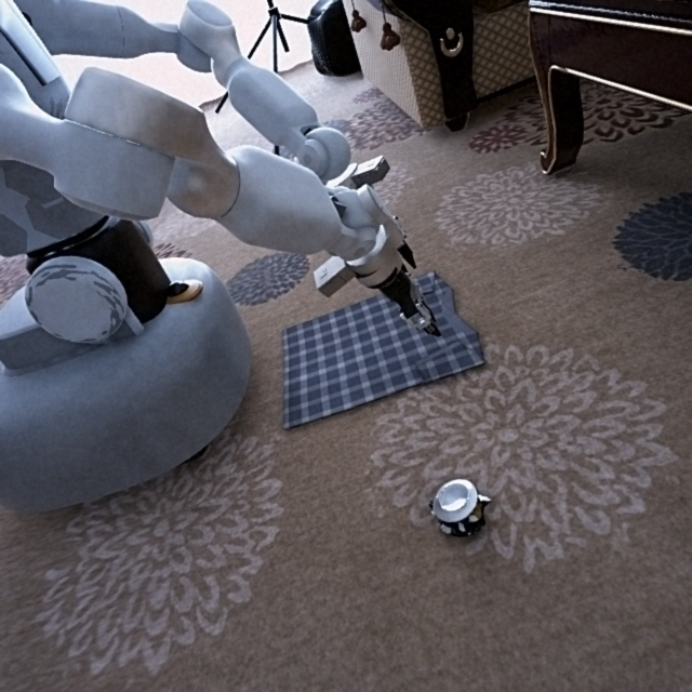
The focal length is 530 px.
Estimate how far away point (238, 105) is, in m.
1.008
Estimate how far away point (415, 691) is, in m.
0.599
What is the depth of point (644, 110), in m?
1.491
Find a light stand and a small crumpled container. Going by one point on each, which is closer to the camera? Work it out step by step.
Light stand: at (276, 54), depth ≈ 253.1 cm
Small crumpled container: at (463, 506), depth ≈ 68.8 cm
Comparison: 68.8 < 253.1
Closer to the camera: small crumpled container
